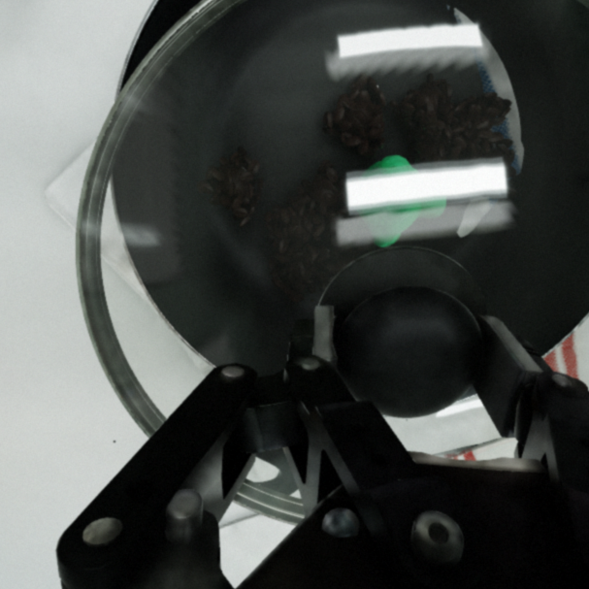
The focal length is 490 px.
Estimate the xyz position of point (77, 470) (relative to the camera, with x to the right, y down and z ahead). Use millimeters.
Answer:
(-191, 155, 429)

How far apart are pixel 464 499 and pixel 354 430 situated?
0.071 ft

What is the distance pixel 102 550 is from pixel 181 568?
1.3 centimetres

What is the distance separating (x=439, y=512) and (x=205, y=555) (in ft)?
0.123

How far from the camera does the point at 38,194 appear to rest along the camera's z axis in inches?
13.06

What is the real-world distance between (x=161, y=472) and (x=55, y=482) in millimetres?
422

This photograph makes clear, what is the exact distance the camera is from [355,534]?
0.079 meters

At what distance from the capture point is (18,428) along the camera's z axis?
41.2 centimetres

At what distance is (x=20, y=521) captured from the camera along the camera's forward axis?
0.456 meters

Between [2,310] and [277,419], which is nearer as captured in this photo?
[277,419]

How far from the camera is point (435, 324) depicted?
14.0 centimetres

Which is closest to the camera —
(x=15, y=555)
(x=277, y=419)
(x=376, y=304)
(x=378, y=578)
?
(x=378, y=578)

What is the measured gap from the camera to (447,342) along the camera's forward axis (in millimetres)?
142

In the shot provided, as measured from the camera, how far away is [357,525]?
7.9 cm

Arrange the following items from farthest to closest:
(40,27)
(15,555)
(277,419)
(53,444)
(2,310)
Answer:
(15,555) > (53,444) > (2,310) > (40,27) > (277,419)

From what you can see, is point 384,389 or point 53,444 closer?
point 384,389

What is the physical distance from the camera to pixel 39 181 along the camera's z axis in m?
0.328

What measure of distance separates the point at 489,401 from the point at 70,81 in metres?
0.302

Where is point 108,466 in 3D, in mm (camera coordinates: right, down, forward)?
(-163, 150, 426)

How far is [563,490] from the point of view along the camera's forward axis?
0.259 ft

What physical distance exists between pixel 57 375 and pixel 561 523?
39.0 centimetres

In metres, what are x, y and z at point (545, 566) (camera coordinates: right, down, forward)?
(0.038, 0.041, 0.073)

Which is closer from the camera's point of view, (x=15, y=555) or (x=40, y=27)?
(x=40, y=27)
